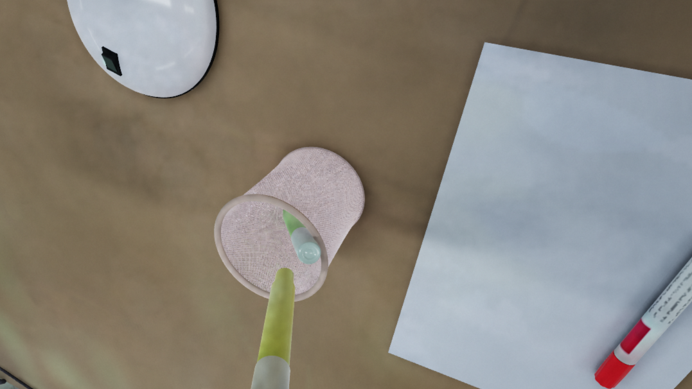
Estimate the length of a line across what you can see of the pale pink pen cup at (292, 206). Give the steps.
Real size ≈ 12.5 cm
Edge pixels: (248, 288), (325, 149)
Apparent size = √((325 - 248)² + (288 - 149)²) = 159 px
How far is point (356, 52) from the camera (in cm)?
31.5
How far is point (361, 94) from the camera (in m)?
0.33
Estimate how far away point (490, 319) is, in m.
0.38
